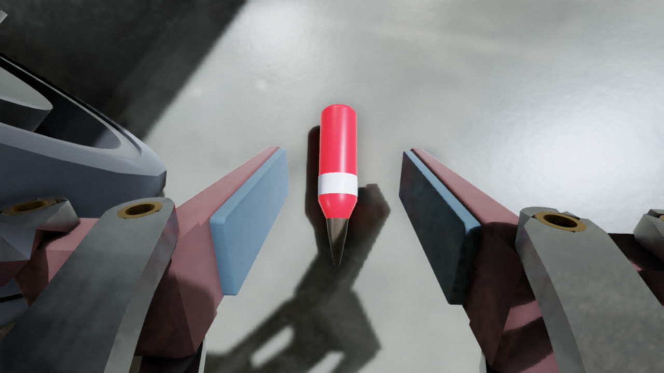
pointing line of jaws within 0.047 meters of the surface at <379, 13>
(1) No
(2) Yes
1

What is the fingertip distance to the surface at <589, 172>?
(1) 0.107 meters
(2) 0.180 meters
1

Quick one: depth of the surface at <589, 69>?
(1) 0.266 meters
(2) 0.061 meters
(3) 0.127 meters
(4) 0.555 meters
3

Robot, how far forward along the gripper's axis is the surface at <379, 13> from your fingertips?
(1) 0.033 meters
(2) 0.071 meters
2

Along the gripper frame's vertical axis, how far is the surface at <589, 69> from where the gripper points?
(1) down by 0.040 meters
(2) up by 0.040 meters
2

